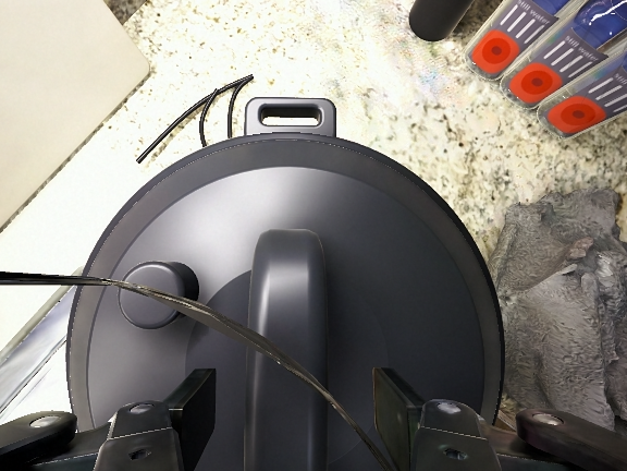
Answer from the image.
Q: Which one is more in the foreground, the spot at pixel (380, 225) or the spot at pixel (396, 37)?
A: spot at pixel (380, 225)
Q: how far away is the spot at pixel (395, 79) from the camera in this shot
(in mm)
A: 448
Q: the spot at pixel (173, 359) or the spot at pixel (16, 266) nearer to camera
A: spot at pixel (173, 359)
